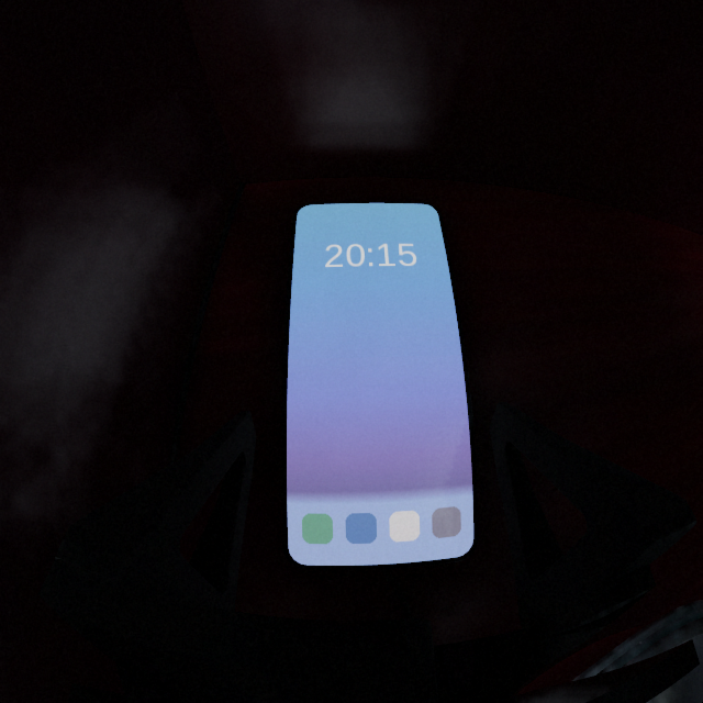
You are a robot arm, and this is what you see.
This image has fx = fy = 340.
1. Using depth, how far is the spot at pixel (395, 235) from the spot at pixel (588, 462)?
12.6 centimeters
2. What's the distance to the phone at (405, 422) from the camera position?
12.8 centimeters
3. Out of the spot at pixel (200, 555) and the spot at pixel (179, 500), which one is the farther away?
The spot at pixel (200, 555)
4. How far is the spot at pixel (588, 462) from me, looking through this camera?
6.7 centimeters
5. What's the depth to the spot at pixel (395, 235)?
15.5 centimeters
